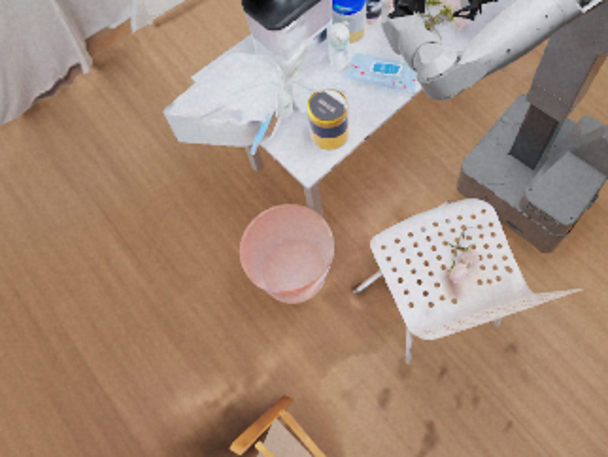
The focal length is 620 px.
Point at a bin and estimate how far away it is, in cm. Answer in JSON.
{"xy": [301, 267], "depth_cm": 251.1}
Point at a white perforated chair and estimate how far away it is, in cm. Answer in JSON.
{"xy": [444, 310], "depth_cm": 205.5}
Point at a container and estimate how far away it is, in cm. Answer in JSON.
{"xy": [295, 50], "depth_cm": 201.6}
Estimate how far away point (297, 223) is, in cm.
246.5
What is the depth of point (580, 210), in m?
2.280
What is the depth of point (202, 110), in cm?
189.3
